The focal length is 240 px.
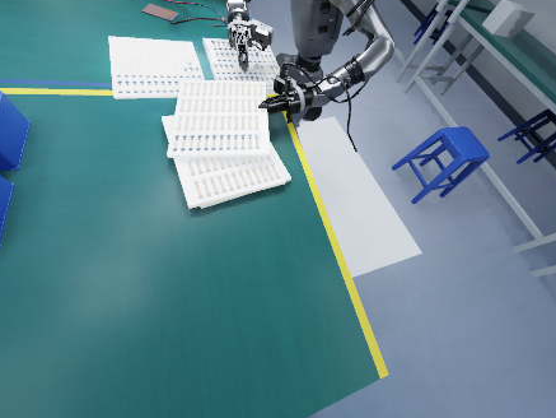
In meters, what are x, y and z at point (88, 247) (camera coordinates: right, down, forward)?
(-0.309, 0.061, 0.448)

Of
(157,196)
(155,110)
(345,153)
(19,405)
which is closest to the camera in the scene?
(19,405)

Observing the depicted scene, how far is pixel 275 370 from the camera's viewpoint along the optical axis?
0.408 m

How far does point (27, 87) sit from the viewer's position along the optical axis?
574 mm

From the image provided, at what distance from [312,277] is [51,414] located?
15.57 inches

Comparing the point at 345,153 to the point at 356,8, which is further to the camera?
the point at 345,153

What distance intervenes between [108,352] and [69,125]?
1.492 feet

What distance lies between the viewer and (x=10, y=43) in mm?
621

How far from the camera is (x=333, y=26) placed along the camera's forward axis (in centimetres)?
66.9

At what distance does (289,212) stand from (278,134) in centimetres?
23.5

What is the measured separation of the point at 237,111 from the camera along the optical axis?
23.40 inches

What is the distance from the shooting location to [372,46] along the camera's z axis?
1.825 ft

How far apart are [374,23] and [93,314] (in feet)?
2.631

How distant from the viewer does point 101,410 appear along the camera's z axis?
361 millimetres

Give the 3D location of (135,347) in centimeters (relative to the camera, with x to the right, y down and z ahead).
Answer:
(-20.3, 20.1, 39.6)

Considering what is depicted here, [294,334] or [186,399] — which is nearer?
[186,399]

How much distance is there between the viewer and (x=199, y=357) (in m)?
0.401
